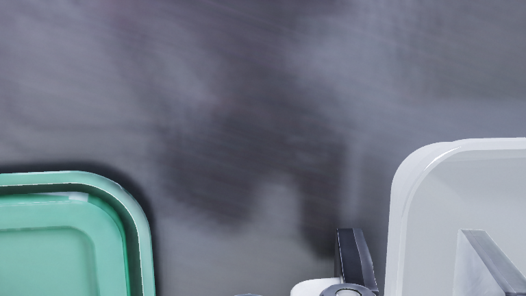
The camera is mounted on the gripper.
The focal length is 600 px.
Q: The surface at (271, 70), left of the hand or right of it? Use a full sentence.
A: Compared with the jaws, the surface at (271, 70) is off to the left.
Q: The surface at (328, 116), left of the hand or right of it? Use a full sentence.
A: Compared with the jaws, the surface at (328, 116) is off to the left.
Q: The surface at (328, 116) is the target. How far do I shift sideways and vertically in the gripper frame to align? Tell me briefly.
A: It's 22 mm left and 39 mm up.
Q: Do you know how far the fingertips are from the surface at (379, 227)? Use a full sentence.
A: The gap between the jaw tips and the surface at (379, 227) is about 16 mm.
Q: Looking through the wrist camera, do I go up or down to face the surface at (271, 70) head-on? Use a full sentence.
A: For pointing at the surface at (271, 70), the required shift in the wrist image is up.
